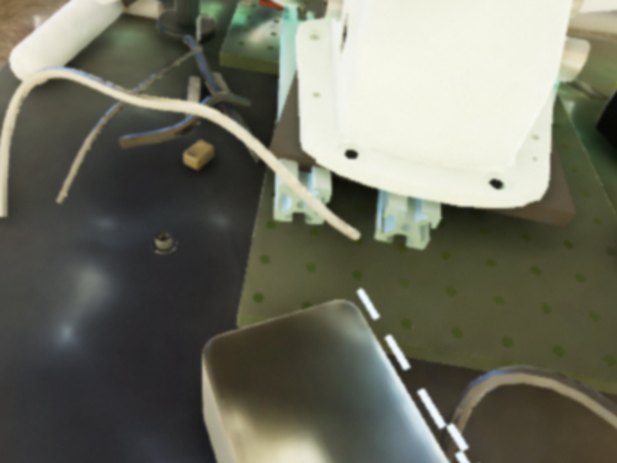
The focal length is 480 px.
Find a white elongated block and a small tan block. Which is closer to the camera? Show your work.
White elongated block: at (89, 5), depth ≈ 39.7 cm
Small tan block: at (198, 157), depth ≈ 31.7 cm
Depths: 31.7 < 39.7
Closer: small tan block
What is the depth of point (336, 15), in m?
0.319
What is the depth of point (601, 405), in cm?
15.3
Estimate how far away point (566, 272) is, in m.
0.275
